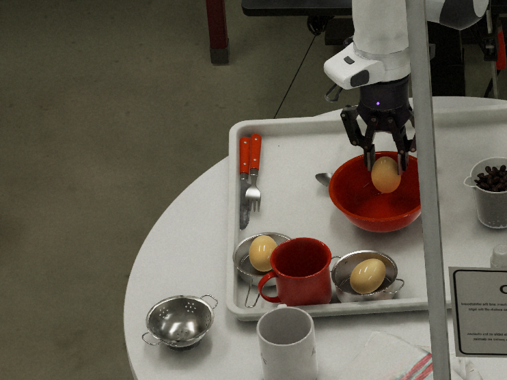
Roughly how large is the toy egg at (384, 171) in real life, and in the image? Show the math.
Actual size ≈ 5.6 cm
Edges: (380, 157), (390, 191)
Size in the image = sqrt((390 - 380)^2 + (191 - 157)^2) = 35 px
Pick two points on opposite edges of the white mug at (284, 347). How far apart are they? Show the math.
Actual size ≈ 8.0 cm
Edges: (259, 350), (315, 345)
Size in the image = sqrt((315 - 259)^2 + (350 - 345)^2) = 56 px
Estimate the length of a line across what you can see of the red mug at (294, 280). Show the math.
Actual size ≈ 10.2 cm
Edges: (293, 238), (295, 306)
Size in the image = sqrt((295 - 293)^2 + (306 - 238)^2) = 68 px
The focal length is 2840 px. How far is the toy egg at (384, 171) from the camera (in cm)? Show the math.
Distance from the camera = focal length * actual size / size in the image = 2840 * 5.6 / 35 = 454.4 cm
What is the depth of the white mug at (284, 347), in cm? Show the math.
Distance from the camera = focal length * actual size / size in the image = 2840 * 8.0 / 56 = 405.7 cm
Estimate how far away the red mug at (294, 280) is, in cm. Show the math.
Distance from the camera = focal length * actual size / size in the image = 2840 * 10.2 / 68 = 426.0 cm
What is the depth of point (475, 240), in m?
4.297
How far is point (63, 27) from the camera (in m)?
5.955
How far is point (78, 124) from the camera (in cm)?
571.5
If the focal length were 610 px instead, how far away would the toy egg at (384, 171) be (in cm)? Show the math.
Distance from the camera = focal length * actual size / size in the image = 610 * 5.6 / 35 = 97.6 cm
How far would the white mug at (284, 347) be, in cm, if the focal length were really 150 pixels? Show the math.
Distance from the camera = focal length * actual size / size in the image = 150 * 8.0 / 56 = 21.4 cm
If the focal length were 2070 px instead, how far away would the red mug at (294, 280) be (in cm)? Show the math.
Distance from the camera = focal length * actual size / size in the image = 2070 * 10.2 / 68 = 310.5 cm
